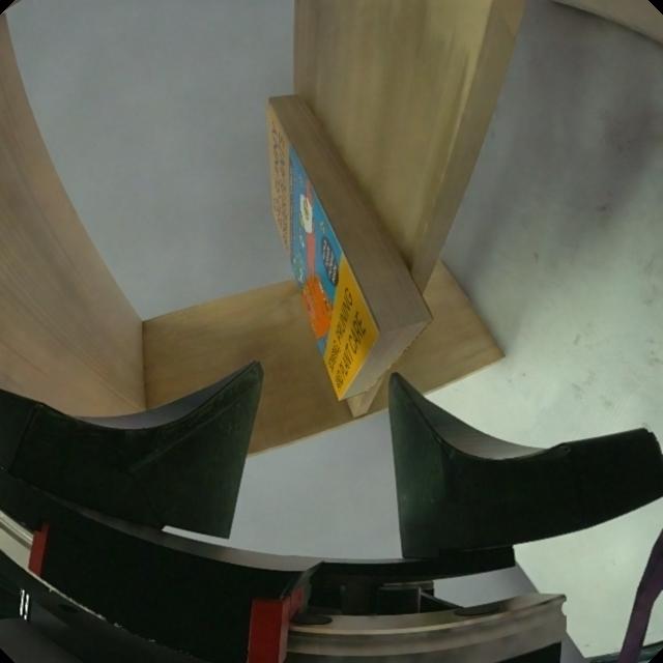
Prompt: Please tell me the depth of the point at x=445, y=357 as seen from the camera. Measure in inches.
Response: About 13.6 inches.

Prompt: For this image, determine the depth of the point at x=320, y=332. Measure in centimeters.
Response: About 22.9 centimeters.

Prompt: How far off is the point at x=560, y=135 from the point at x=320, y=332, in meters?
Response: 0.274 meters

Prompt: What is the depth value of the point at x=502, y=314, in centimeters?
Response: Its depth is about 34.1 centimeters.

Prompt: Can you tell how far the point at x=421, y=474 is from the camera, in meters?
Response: I'd estimate 0.082 meters.

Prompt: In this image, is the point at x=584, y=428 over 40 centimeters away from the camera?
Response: No

